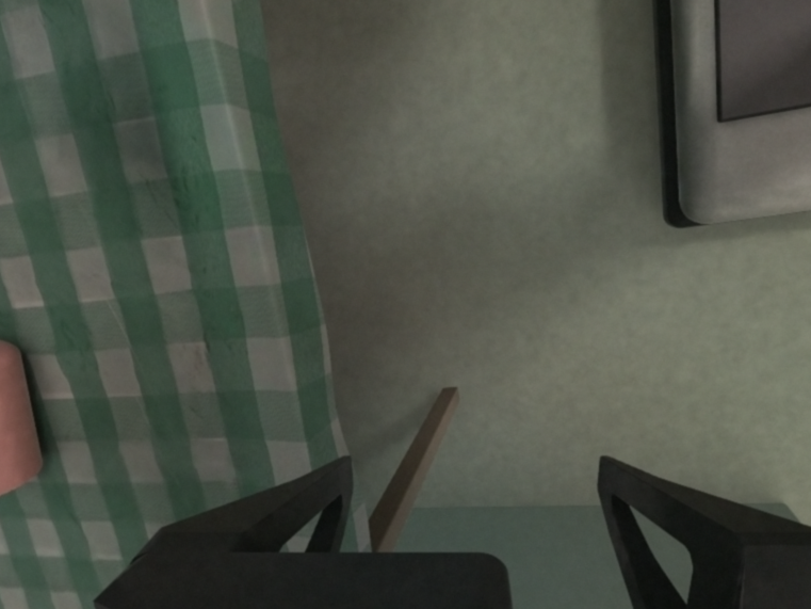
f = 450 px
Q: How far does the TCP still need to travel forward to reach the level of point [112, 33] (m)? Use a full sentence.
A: The forward distance from the fingertips along the gripper's axis to point [112, 33] is 0.160 m.
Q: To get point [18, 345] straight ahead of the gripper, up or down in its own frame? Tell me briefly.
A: Go down.
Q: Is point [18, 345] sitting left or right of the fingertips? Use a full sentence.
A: Relative to the end effector, point [18, 345] falls on the left.
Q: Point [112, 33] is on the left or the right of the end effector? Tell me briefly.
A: Relative to my fingers, point [112, 33] is on my left.
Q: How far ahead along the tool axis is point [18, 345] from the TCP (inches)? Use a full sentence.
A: The forward offset of point [18, 345] from the gripper's fingertips along the approach axis is 6.9 in.
